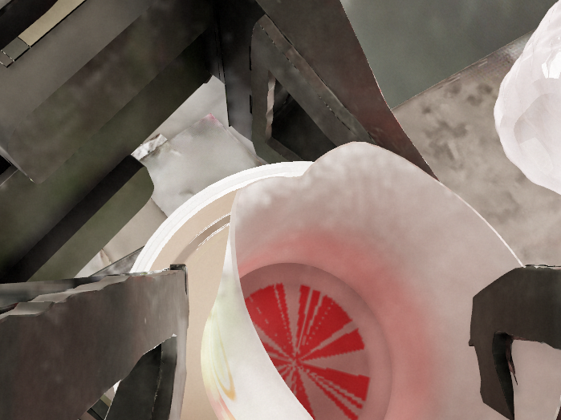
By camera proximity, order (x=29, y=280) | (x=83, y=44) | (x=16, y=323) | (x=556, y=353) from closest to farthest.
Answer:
1. (x=16, y=323)
2. (x=556, y=353)
3. (x=83, y=44)
4. (x=29, y=280)

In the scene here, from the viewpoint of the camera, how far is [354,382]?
0.156m

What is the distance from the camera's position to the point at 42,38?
0.106 m

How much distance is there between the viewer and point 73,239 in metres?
0.146

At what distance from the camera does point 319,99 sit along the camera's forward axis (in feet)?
0.384

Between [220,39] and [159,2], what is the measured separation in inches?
1.65

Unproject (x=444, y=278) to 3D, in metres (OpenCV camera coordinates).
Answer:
(0.030, 0.012, 0.110)

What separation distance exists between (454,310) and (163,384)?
0.178 ft

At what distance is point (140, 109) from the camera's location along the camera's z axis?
14.2 cm

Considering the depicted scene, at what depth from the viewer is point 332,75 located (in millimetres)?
117

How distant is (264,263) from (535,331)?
0.085 metres

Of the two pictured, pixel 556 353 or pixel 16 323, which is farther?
pixel 556 353

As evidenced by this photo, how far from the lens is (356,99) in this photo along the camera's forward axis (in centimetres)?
11.9

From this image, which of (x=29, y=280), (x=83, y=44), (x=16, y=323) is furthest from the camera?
(x=29, y=280)

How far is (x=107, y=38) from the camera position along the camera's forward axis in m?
0.107

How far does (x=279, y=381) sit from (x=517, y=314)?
0.034m

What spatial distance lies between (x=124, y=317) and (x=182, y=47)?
0.082 meters

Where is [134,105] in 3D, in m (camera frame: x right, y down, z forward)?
(-0.034, -0.024, 0.138)

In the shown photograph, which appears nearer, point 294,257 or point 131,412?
point 131,412

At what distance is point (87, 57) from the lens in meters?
0.105

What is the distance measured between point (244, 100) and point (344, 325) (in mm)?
65

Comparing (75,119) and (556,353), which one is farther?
(75,119)

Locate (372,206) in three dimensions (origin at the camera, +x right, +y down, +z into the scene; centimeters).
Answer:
(1.6, -0.1, 10.8)
